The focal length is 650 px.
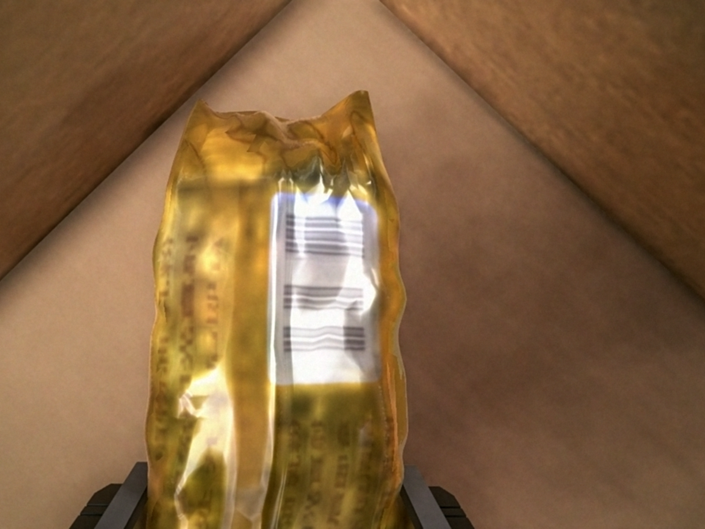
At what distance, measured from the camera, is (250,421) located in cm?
12.0

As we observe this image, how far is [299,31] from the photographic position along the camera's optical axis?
217 millimetres

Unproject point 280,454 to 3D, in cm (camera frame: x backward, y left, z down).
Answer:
(-11.9, 1.3, 3.5)

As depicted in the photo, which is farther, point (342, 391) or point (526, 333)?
point (526, 333)

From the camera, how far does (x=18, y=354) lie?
0.635 feet

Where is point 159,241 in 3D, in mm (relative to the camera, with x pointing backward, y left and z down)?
(-129, 39, -5)

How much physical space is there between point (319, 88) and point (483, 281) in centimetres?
8.3

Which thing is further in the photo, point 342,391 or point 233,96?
point 233,96

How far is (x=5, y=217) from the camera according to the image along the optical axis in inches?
6.75

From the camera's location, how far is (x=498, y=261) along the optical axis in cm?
21.6

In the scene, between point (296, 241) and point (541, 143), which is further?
point (541, 143)

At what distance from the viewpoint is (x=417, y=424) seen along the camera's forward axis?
0.675 feet

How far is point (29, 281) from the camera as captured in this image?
197 mm

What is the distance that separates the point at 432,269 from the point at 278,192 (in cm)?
9.4

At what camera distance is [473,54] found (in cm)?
20.8

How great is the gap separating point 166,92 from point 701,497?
211 millimetres

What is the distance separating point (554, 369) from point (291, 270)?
0.120m
